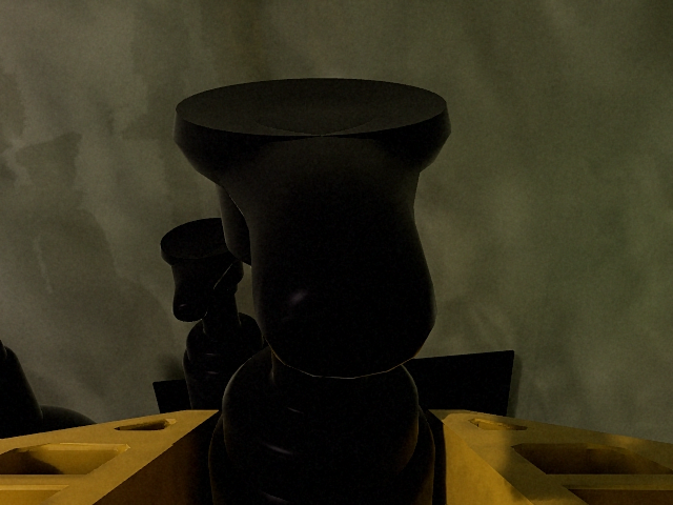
| pixel 592,43 distance from viewpoint | 18.8 centimetres |
| pixel 347,71 distance from viewpoint | 18.5 centimetres |
| pixel 586,85 distance from viewpoint | 19.4 centimetres |
| pixel 422,80 distance from viewpoint | 18.9 centimetres |
| pixel 567,87 distance from viewpoint | 19.4 centimetres |
| pixel 667,173 distance from viewpoint | 21.3 centimetres |
| distance pixel 592,43 to pixel 526,352 | 13.0 centimetres |
| pixel 526,352 depth | 24.8 centimetres |
